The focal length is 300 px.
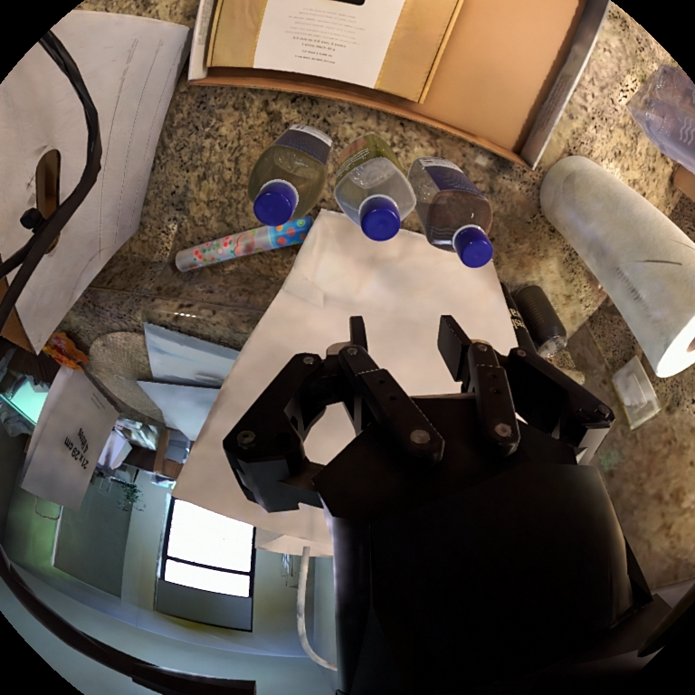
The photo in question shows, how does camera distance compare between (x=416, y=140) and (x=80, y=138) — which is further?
(x=416, y=140)

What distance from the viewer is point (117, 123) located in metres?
0.169

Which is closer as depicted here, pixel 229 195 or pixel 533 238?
pixel 229 195

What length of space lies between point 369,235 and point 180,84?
0.310 m

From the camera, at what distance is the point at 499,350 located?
0.825 ft

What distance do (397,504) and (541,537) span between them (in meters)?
0.040

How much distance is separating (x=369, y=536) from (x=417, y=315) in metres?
0.257

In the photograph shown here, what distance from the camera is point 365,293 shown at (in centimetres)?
30.8

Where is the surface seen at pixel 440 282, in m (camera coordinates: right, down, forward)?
(0.100, -0.070, 0.309)

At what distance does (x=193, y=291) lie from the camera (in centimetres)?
40.3

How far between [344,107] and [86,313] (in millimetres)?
476

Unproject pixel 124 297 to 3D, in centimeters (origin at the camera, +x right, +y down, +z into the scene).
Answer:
(-32.6, -7.3, 35.1)

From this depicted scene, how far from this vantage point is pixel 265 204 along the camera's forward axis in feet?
0.617

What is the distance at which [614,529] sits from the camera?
0.035m

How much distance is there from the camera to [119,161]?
0.703ft

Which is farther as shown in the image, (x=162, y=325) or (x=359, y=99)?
(x=162, y=325)

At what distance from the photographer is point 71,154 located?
13.1cm
